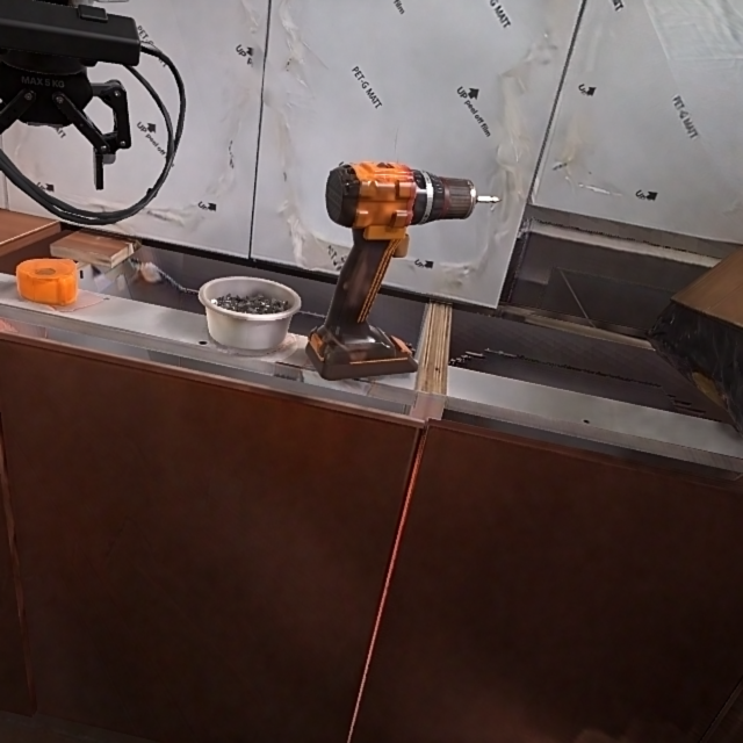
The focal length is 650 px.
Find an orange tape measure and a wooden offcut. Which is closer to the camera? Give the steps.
Orange tape measure: pixel (47, 282), depth ≈ 73.6 cm
Wooden offcut: pixel (108, 250), depth ≈ 92.9 cm
Depths: 73.6 < 92.9
Closer to the camera: orange tape measure
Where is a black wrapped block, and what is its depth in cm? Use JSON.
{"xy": [690, 336], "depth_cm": 82.3}
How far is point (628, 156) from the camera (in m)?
0.825
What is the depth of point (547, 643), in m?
0.841
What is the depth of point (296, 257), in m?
0.942
